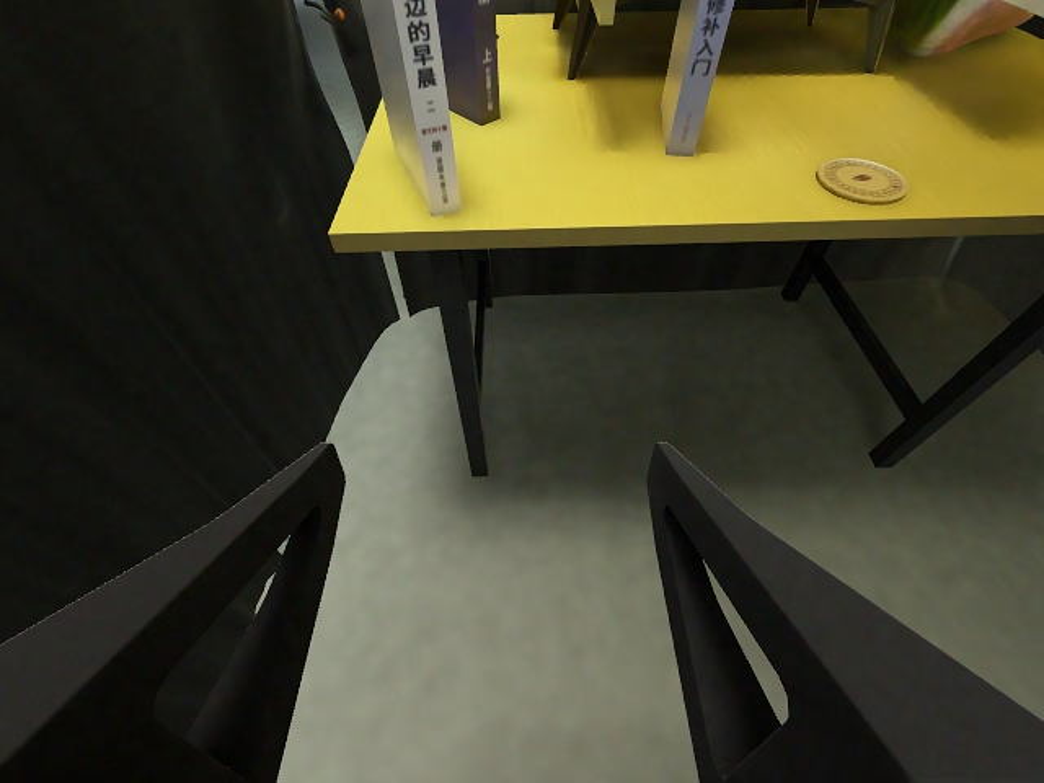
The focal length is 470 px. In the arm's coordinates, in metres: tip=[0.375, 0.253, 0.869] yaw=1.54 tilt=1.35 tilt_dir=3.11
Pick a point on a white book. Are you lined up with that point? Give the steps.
White book: at (410, 23)
Going straight down, the gripper lands at: (523, 721)
Offset right in the image ≈ -0.086 m
Offset up in the image ≈ 0.429 m
Image right, in the arm's axes = (cos(yaw), sin(yaw)) = (cos(1.54), sin(1.54)) = (0.031, 1.000)
Image up, in the arm's axes = (-sin(yaw), cos(yaw)) = (-1.000, 0.031)
Move = offset right * image right + offset up * image up = -0.086 * (0.031, 1.000) + 0.429 * (-1.000, 0.031) = (-0.432, -0.073) m
New position = tip + move = (0.375, 0.253) + (-0.432, -0.073) = (-0.057, 0.180) m
Length of the move = sqrt((-0.432)^2 + (-0.073)^2) = 0.438 m
Lined up (within 0.02 m)? 0.438 >= 0.02, so no
